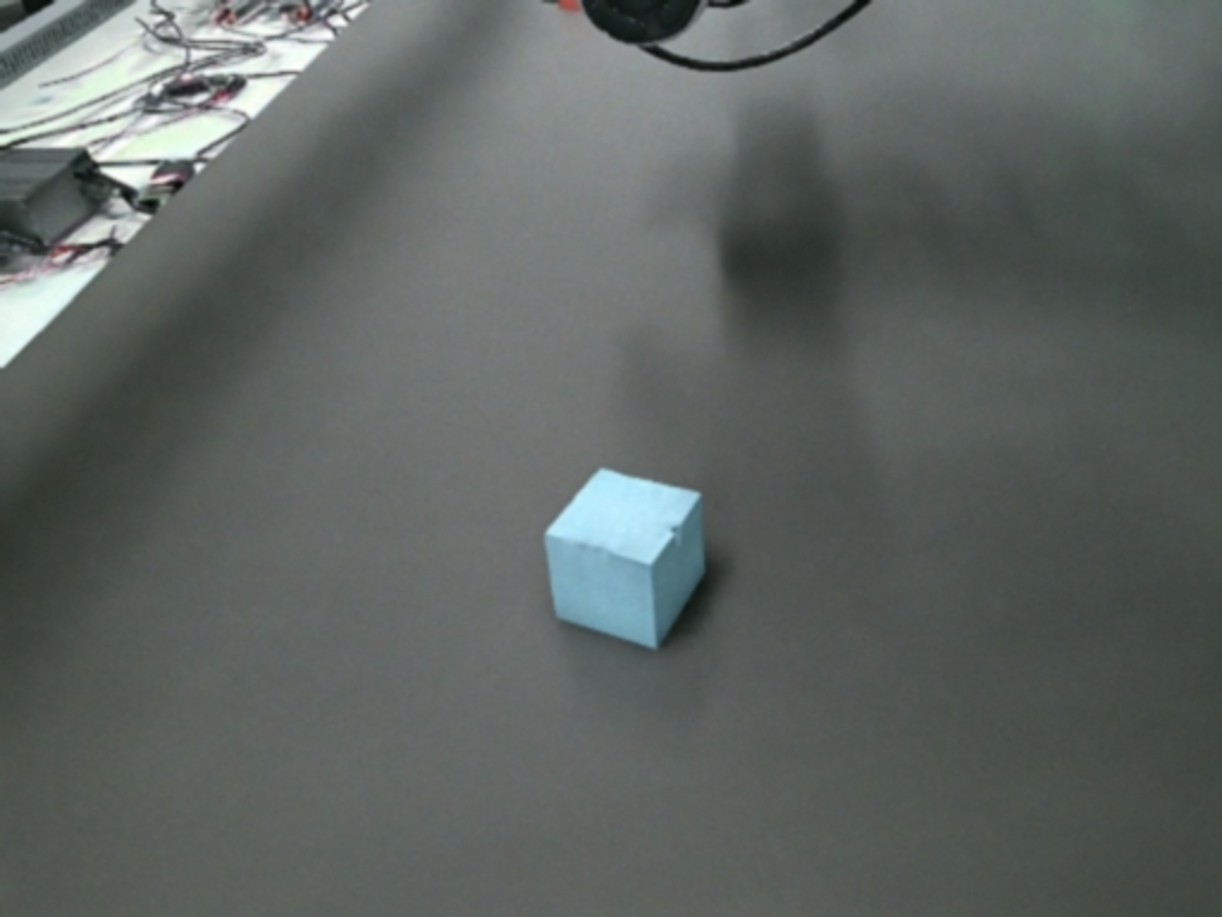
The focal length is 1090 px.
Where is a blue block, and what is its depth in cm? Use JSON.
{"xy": [624, 579], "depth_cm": 53.4}
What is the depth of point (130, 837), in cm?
49.3
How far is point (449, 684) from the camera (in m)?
0.55
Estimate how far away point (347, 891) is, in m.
0.46
